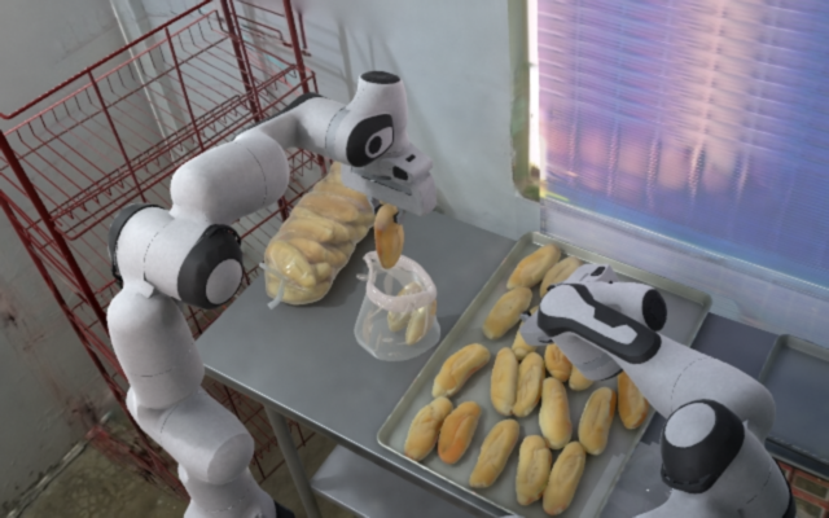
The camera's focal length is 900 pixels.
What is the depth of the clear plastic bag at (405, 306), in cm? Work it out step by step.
Actual size ~ 15.3 cm
Endpoints: (361, 305), (431, 308)
Size in the image = sqrt((431 - 361)**2 + (308 - 305)**2) = 70 px
Depth = focal length * actual size / size in the image = 900 * 15.3 / 70 = 196.7 cm
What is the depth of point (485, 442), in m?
1.759
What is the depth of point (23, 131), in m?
2.424
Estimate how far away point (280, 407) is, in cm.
190.5
